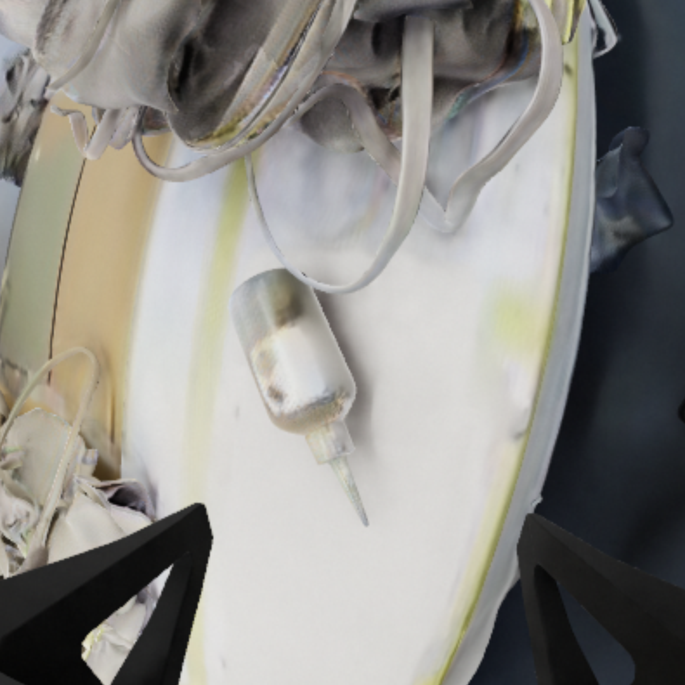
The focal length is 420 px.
Question: Which is closest to the pincers, the surface at (80, 37) or the glue bottle at (276, 332)? Tell me briefly.
Answer: closer: the glue bottle at (276, 332)

Question: How much do the fingers need to go left or right to get in line with the surface at (240, 54)? Use centimetres. Round it. Answer in a sentence.
Answer: It comes to 6 centimetres left.

Question: What advance is still needed to bring the fingertips level with the surface at (240, 54)? Use centimetres. Round it. Tell me briefly.
Answer: About 12 centimetres along the axis.

